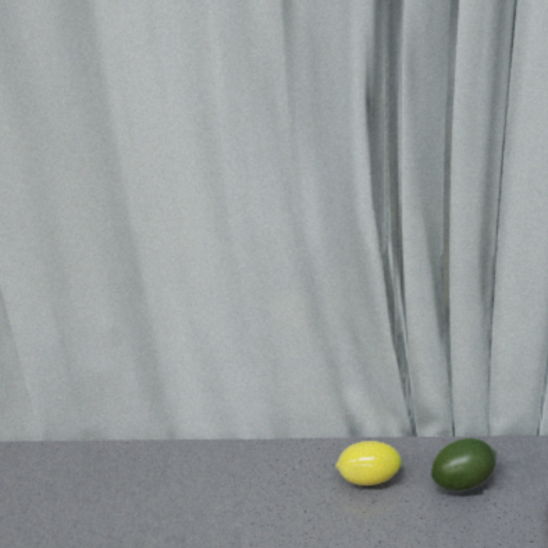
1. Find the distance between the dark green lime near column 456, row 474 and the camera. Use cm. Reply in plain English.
The dark green lime near column 456, row 474 sits about 109.2cm away.
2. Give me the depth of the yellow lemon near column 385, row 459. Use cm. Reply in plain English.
Its depth is about 110.9cm.
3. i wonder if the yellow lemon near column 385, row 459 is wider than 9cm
No.
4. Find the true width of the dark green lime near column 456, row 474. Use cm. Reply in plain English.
8.2cm, roughly.
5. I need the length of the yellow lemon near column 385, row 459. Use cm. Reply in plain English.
Looks like 8.4cm.
